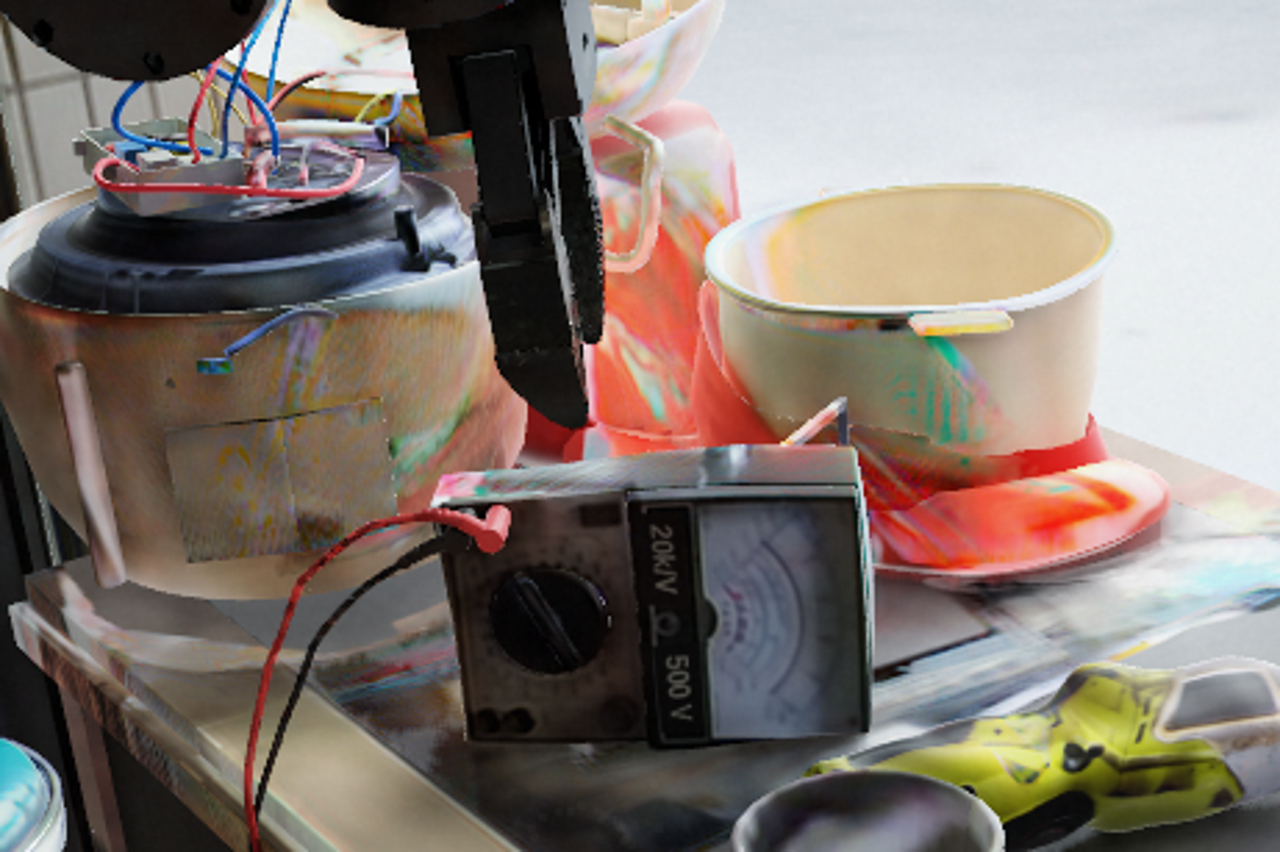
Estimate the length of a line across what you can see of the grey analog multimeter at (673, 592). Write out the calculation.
Physical span ≈ 16.8 cm
Edge pixels: (453, 626), (871, 562)
Span in pixels = √((871 - 453)² + (626 - 562)²) = 423 px
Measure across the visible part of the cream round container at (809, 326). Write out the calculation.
Physical span ≈ 18.0 cm
Edge pixels: (705, 271), (1099, 336)
Span in pixels = √((1099 - 705)² + (336 - 271)²) = 399 px
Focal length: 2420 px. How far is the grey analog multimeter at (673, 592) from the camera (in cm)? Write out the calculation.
Distance = focal length × physical span / span in pixels = 2420 × 16.8 / 423 = 96.1 cm
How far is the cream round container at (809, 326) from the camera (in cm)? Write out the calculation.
Distance = focal length × physical span / span in pixels = 2420 × 18.0 / 399 = 109.2 cm
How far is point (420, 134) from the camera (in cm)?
111.5
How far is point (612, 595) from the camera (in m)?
0.944
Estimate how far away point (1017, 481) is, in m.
1.063
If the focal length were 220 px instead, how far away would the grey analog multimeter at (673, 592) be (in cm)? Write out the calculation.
Distance = focal length × physical span / span in pixels = 220 × 16.8 / 423 = 8.7 cm
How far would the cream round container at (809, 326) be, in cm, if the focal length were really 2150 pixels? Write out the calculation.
Distance = focal length × physical span / span in pixels = 2150 × 18.0 / 399 = 97.0 cm
